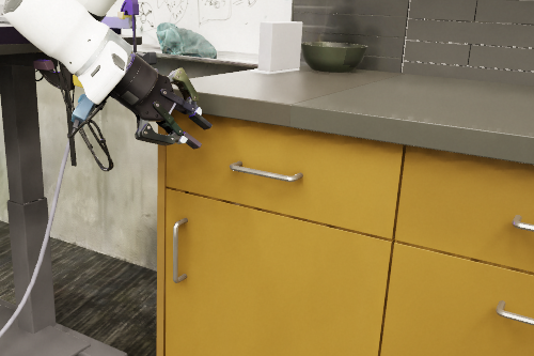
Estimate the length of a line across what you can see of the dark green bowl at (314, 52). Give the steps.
Actual size ≈ 14.4 cm
Opposite edges: (302, 55), (363, 59)
Apparent size = sqrt((363 - 302)^2 + (59 - 55)^2) = 61 px
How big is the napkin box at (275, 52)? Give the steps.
Actual size ≈ 11.5 cm
Opposite edges: (274, 73), (278, 21)
Apparent size = sqrt((278 - 274)^2 + (73 - 21)^2) = 52 px
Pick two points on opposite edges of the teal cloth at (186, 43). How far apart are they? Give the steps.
Actual size ≈ 8.7 cm
Opposite edges: (185, 55), (188, 29)
Apparent size = sqrt((188 - 185)^2 + (55 - 29)^2) = 26 px
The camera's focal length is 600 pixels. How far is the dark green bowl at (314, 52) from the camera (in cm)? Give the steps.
Distance from the camera = focal length * actual size / apparent size = 600 * 14.4 / 61 = 141.6 cm
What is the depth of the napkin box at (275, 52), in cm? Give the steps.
Distance from the camera = focal length * actual size / apparent size = 600 * 11.5 / 52 = 132.7 cm
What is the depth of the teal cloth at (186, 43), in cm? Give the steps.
Distance from the camera = focal length * actual size / apparent size = 600 * 8.7 / 26 = 200.8 cm
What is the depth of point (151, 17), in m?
2.017
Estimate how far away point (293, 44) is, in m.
1.406
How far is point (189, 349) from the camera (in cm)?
125.4
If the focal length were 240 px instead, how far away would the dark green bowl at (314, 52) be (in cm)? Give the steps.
Distance from the camera = focal length * actual size / apparent size = 240 * 14.4 / 61 = 56.7 cm
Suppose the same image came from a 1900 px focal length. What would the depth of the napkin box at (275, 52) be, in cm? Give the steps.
Distance from the camera = focal length * actual size / apparent size = 1900 * 11.5 / 52 = 420.2 cm
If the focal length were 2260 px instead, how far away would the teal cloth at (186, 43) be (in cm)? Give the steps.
Distance from the camera = focal length * actual size / apparent size = 2260 * 8.7 / 26 = 756.2 cm
